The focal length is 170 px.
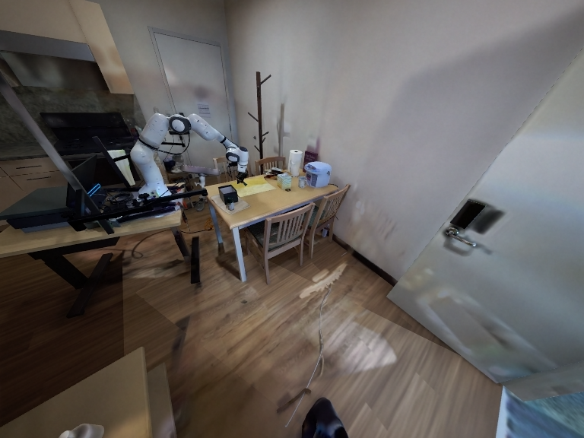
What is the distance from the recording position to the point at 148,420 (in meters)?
0.732

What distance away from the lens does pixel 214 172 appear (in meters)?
0.838

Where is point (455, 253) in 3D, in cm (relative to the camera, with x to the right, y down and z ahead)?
(113.4, 24.0, 117.3)

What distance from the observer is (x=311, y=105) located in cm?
194.2

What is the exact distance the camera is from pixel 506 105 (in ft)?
3.056

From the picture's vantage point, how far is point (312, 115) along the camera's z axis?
6.502ft

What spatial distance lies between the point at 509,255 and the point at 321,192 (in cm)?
137.7

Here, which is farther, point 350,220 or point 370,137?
point 350,220

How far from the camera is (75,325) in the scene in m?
1.353

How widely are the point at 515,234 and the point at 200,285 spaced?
2365 mm

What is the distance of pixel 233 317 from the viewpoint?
148.7cm

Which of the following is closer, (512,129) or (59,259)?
(512,129)

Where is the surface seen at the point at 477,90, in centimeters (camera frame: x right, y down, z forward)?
(109.2, -75.7, 99.1)

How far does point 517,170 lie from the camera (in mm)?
856

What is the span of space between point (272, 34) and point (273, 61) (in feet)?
0.788

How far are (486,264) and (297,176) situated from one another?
179.3 cm

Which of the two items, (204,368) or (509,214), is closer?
(509,214)
